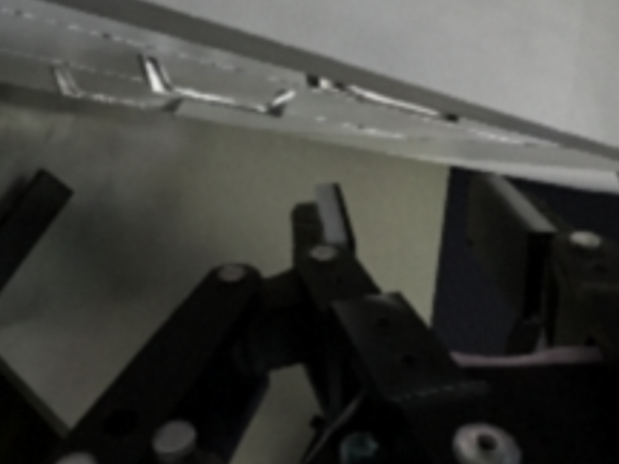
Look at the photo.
For this image, determine the depth of the point at [1, 439]. Measure in mm. 639 millimeters
Estimate the camera's range to the point at [279, 179]. Measure in mm. 1467 millimeters
For this image, determine the depth of the point at [41, 350]. Measure in mm. 1119 millimeters
Estimate depth: the point at [41, 373]. Measure in mm. 1128 millimeters
